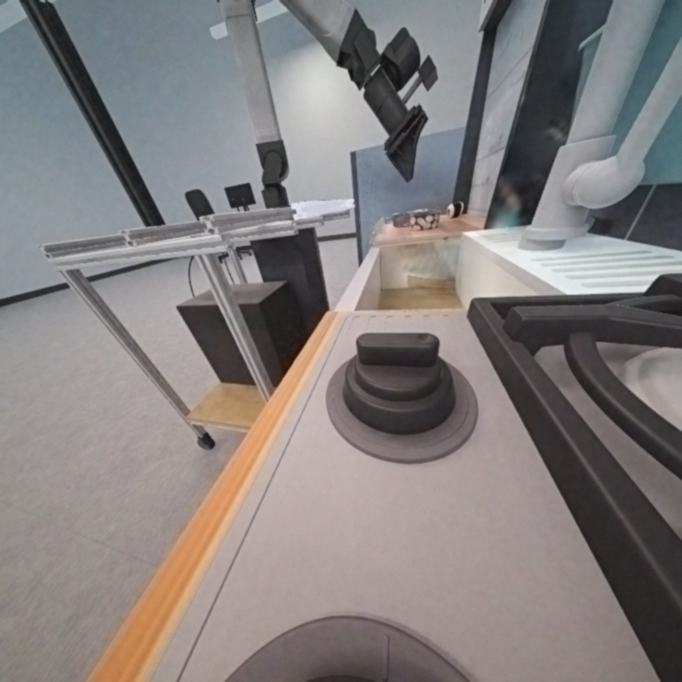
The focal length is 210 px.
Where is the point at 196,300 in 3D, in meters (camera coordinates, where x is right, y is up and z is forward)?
(-0.373, 0.104, 0.543)

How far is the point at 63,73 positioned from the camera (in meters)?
0.239

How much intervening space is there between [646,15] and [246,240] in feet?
1.434

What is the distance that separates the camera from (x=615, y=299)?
0.086m

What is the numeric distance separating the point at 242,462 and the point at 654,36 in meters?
0.380

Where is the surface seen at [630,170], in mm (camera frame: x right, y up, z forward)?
(205, 121, 149)

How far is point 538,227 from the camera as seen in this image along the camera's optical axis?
0.217 m

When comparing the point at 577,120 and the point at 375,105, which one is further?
the point at 375,105

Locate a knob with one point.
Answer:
(379, 383)

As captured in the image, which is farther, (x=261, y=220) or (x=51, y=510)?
(x=51, y=510)

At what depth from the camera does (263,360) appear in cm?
56.5

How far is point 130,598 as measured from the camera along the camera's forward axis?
1.366 feet

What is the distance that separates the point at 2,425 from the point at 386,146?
1.811 m

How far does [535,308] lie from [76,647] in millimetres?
829

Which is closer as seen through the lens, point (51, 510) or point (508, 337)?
point (508, 337)

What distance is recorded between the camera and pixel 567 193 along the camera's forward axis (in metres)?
0.185

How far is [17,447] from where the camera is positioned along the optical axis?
0.788m

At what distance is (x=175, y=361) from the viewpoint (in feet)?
3.787
